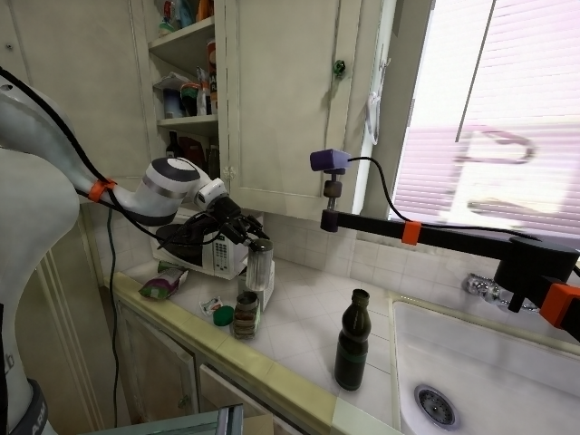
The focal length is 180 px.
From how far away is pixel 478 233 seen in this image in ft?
2.118

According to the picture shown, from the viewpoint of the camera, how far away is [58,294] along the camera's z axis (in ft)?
2.249

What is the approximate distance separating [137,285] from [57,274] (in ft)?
0.817

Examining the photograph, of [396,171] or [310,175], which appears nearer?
[310,175]

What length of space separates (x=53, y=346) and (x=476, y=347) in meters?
1.667

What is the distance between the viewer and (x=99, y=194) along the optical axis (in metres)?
0.395

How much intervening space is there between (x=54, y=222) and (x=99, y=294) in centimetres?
87.2

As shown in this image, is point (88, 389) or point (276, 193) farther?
point (88, 389)

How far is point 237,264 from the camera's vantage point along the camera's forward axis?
80.4 cm

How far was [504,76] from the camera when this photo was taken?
1.808 ft

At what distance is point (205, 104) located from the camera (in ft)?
2.433

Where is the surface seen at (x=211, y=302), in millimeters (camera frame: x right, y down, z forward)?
(-281, 304, 661)

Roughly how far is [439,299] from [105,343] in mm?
1436

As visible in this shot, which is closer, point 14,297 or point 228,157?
point 14,297

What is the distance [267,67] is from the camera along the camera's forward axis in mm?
531

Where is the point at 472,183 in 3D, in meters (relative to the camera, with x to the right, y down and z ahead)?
(0.624, -0.116, 0.629)

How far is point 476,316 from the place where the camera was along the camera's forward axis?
2.251 ft
